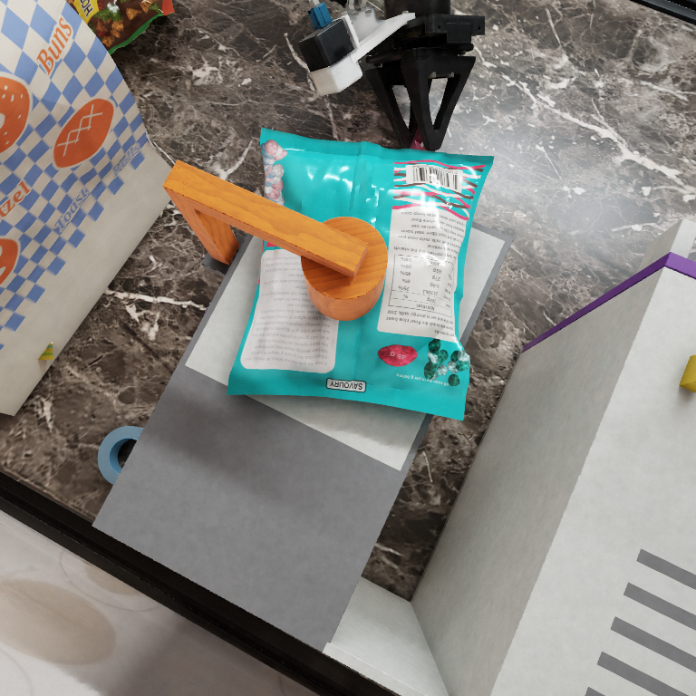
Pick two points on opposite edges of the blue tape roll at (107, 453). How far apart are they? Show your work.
True size ≈ 4.7 cm
Opposite edges: (102, 473), (127, 426)
Apparent size = √((127 − 102)² + (473 − 426)²) = 53 px
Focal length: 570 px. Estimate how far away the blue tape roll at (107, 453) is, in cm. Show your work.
Depth = focal length × true size / apparent size = 570 × 4.7 / 53 = 50.5 cm
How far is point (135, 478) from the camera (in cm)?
31.0
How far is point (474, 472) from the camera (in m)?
0.480
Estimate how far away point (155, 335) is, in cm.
54.9
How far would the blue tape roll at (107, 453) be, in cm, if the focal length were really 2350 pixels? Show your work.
Depth = focal length × true size / apparent size = 2350 × 4.7 / 53 = 208.4 cm
